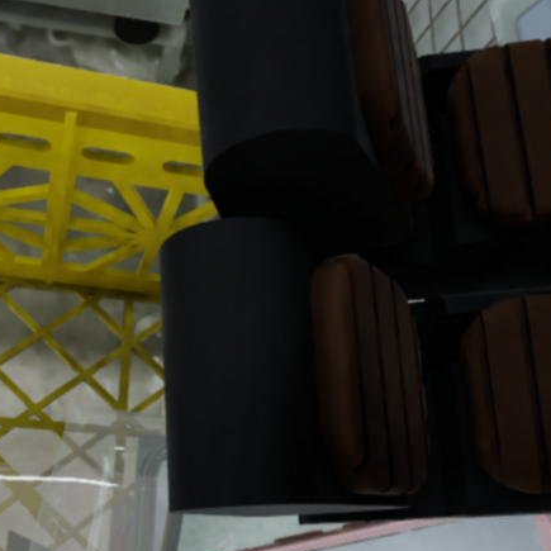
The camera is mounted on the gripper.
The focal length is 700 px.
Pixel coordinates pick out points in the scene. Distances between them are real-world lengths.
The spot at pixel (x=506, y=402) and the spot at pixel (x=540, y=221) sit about 1.7 centimetres from each other.
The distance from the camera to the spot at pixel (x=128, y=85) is 19.5 centimetres.
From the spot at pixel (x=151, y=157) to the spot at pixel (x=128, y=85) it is 2.2 centimetres.
